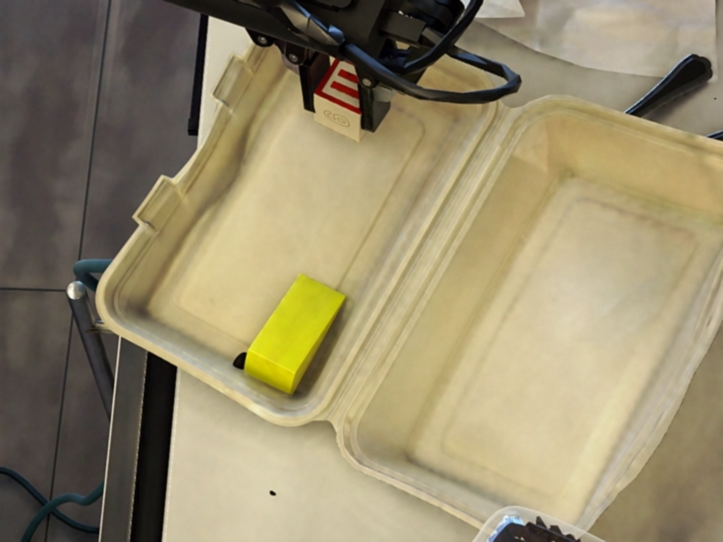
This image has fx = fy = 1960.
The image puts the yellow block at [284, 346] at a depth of 1.067 m.
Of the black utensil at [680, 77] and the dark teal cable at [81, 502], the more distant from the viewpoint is the dark teal cable.
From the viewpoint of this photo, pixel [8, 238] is 2.113 m away.
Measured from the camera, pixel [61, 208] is 2.129 m away.
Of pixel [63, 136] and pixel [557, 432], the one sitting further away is pixel [63, 136].
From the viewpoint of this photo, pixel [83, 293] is 1.211 m away.
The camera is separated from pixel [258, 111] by 1.128 m.
